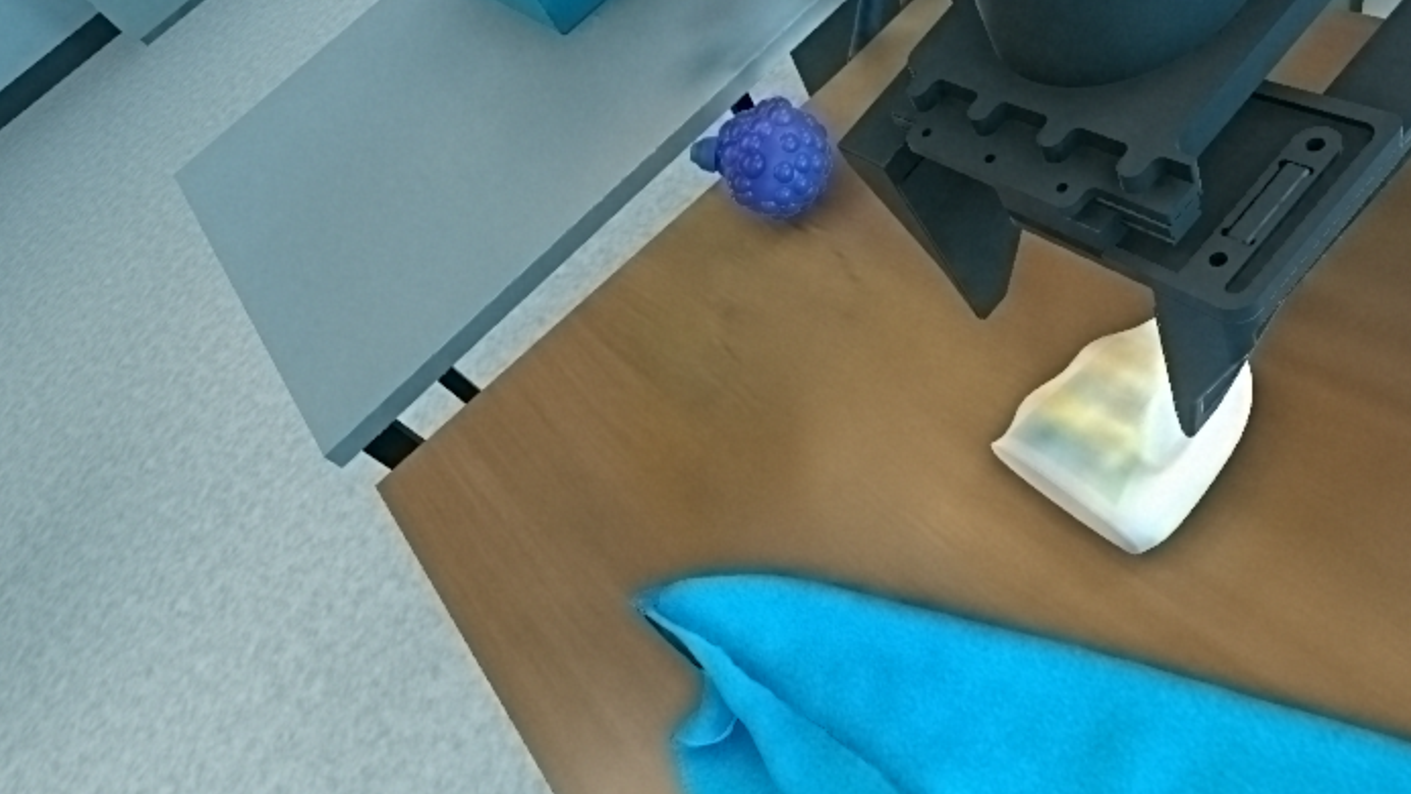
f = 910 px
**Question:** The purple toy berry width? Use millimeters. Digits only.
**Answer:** 53

